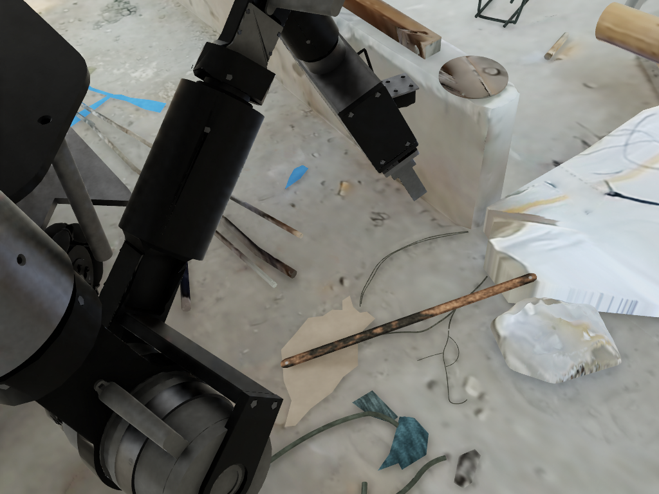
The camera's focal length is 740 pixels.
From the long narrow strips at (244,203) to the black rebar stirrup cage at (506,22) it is 594 mm.
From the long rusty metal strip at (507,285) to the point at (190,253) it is 462 mm.
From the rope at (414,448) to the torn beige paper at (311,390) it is 132 mm.
